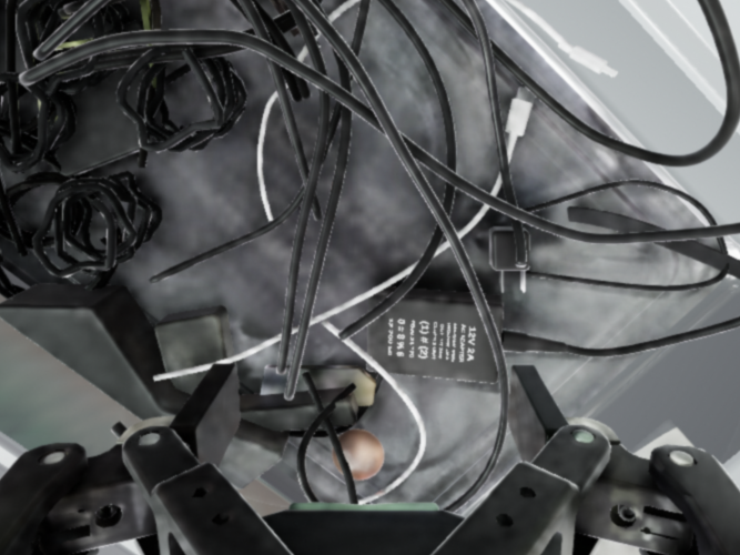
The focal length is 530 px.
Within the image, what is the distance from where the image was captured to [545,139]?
1.008ft

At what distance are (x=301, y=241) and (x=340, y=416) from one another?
0.143 m

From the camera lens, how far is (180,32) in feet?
0.662

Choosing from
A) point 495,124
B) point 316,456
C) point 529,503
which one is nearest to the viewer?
point 529,503

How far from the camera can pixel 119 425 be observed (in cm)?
24.2

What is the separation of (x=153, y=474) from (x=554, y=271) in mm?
279

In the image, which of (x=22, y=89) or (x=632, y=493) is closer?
(x=632, y=493)

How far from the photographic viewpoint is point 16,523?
0.101 metres

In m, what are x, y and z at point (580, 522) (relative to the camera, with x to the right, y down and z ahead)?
(0.048, 0.055, 0.122)

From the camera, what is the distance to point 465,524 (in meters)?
0.092

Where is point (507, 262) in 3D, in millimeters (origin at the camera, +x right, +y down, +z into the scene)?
(79, -9, 297)

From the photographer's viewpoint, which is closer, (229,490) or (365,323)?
(229,490)

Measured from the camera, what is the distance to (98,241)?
34.2cm

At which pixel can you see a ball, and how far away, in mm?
[361,455], 333 mm

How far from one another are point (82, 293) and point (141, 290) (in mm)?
34

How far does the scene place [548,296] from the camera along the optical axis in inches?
13.43

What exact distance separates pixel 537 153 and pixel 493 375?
5.33 inches

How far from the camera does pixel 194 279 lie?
348 mm
